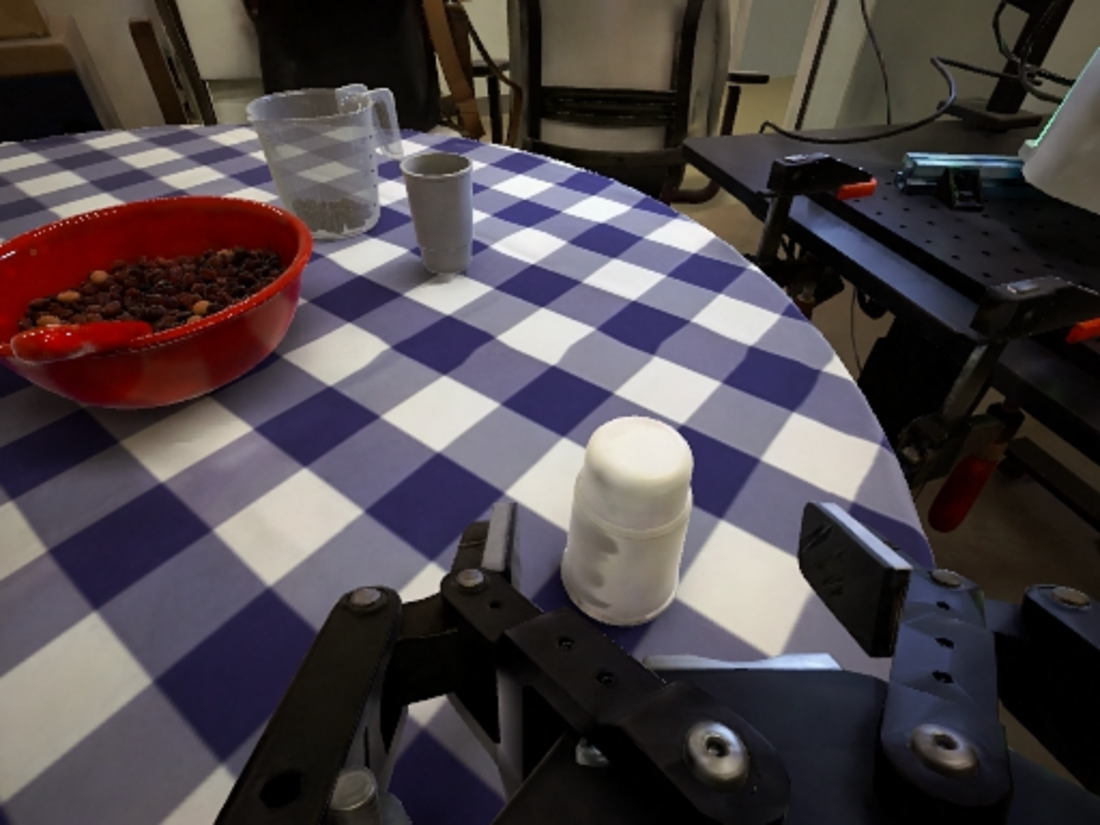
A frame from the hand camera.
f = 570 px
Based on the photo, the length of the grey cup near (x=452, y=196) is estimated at 8 cm.
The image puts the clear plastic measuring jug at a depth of 40 cm.
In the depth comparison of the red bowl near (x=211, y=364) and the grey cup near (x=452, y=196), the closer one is the red bowl.
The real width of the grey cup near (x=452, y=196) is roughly 4 cm.
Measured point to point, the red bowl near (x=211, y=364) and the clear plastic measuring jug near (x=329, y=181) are 19 cm apart.
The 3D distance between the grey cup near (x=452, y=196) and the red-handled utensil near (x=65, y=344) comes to 22 cm.
